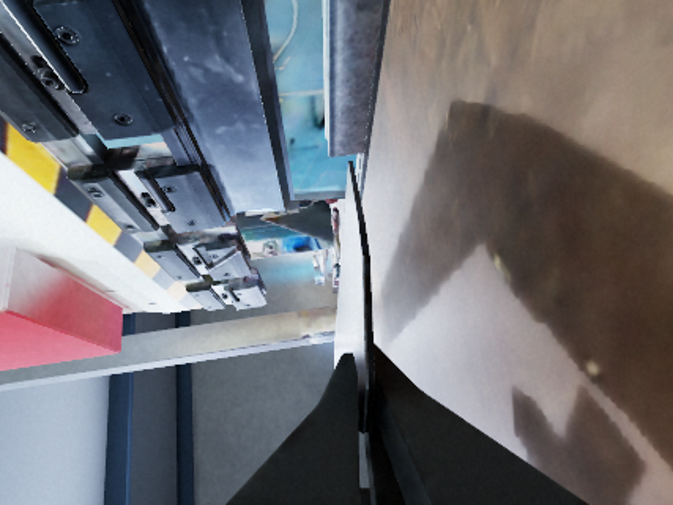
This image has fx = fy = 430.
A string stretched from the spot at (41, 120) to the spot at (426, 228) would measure 37.0 cm.
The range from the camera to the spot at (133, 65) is 35.0 cm.
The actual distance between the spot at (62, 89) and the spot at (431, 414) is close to 44.2 cm.
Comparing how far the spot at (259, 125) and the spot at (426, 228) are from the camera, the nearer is the spot at (426, 228).
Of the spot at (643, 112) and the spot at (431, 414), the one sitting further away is the spot at (643, 112).
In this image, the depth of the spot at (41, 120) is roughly 39.8 cm.
